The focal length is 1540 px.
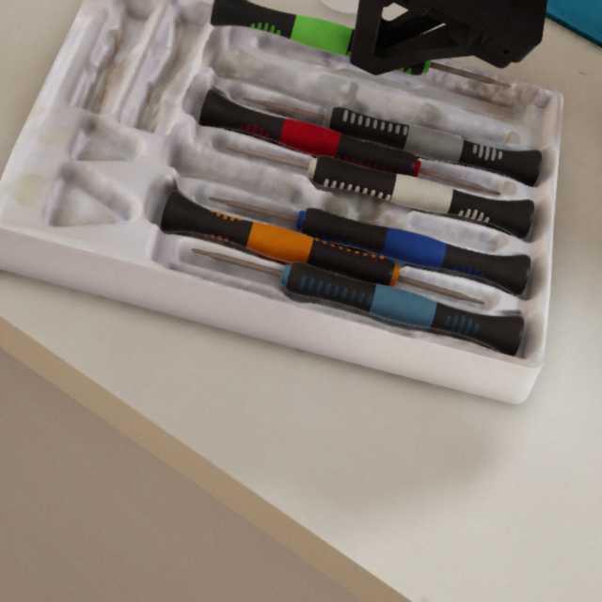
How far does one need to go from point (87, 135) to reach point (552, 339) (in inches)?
8.44

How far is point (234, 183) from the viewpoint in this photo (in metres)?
0.664

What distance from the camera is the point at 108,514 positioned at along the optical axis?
2.354ft

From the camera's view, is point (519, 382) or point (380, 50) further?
point (380, 50)

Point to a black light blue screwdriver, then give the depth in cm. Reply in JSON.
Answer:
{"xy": [422, 313], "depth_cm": 62.2}

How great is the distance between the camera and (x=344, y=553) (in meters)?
0.558

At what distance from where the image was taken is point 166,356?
23.71 inches

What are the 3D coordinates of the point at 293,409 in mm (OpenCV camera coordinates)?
(-3, 42, 598)

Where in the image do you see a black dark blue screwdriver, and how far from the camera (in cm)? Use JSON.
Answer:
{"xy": [503, 272], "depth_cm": 64.9}

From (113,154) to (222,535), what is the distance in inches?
6.78

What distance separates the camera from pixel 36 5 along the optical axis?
2.399 feet

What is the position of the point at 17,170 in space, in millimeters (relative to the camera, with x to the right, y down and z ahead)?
(-114, -52, 620)

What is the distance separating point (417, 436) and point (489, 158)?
0.516ft

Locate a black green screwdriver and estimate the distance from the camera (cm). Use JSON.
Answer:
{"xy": [296, 30], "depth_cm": 68.4}

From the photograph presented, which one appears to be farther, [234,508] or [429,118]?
[429,118]

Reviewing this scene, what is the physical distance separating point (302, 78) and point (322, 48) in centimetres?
3.0

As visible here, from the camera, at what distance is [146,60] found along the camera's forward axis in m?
0.686

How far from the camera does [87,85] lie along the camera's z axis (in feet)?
2.203

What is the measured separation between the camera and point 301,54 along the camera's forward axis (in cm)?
73.0

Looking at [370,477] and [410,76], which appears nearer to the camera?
[370,477]
